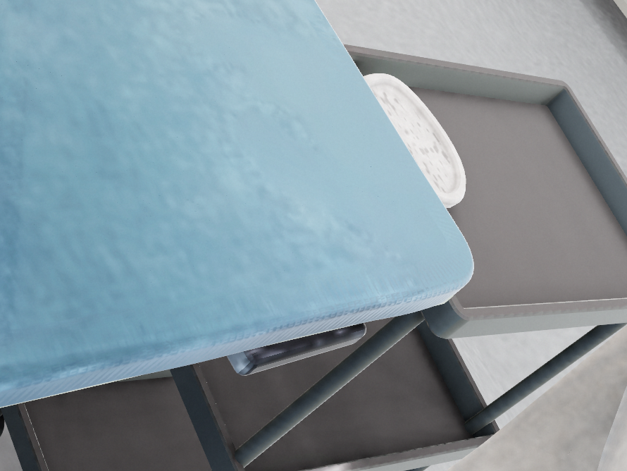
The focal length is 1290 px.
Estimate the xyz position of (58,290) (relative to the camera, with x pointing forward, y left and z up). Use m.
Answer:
(0.690, 0.136, -0.029)

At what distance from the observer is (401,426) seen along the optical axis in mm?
1443

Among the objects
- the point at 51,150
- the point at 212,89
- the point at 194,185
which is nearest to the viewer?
the point at 51,150

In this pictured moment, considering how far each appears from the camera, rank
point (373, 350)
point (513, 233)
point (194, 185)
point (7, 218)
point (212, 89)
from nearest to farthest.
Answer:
1. point (7, 218)
2. point (194, 185)
3. point (212, 89)
4. point (373, 350)
5. point (513, 233)

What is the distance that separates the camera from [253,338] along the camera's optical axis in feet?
2.557

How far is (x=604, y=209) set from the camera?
138.2cm

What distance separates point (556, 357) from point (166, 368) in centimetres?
77.9

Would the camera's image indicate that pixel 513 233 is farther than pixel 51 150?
Yes

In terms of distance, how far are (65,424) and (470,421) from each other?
1.554 feet

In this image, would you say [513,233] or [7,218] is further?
[513,233]

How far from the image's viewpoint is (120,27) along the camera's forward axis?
2.845 feet

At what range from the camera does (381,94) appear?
1145 mm

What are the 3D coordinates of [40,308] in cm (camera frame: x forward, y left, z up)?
(67.5, 14.2, -3.8)

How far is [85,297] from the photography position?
0.700 m

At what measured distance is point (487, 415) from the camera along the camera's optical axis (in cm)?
149.4

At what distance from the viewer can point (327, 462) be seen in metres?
1.334

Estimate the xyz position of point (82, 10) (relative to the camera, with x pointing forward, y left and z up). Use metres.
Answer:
(0.852, 0.152, 0.148)

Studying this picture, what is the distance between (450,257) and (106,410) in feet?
2.411

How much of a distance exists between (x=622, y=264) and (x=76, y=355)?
79.6 cm

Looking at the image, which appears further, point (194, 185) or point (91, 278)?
point (194, 185)

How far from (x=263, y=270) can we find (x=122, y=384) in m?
0.844

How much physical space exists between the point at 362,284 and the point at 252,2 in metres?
0.260

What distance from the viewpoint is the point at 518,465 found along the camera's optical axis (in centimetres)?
44.0
